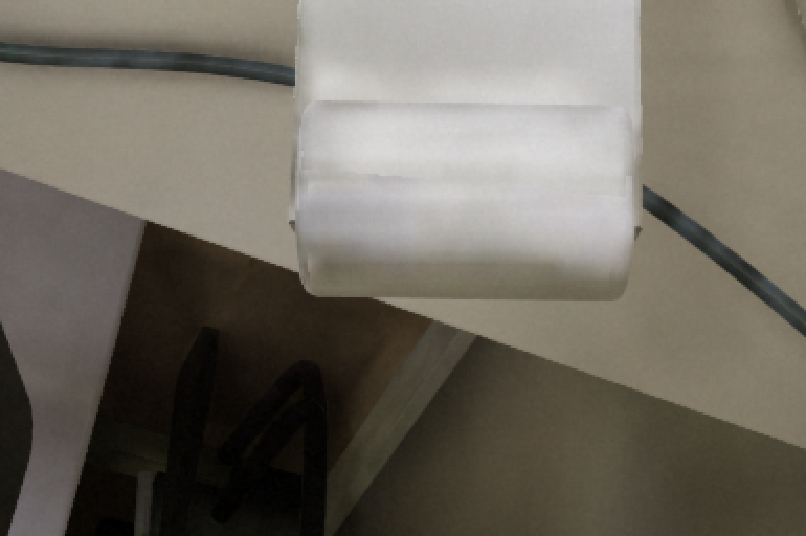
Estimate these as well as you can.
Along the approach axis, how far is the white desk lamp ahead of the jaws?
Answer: 1.8cm.
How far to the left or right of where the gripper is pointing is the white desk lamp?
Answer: 0.4cm to the right.
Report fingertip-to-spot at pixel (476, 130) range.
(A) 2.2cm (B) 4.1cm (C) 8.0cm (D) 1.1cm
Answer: D
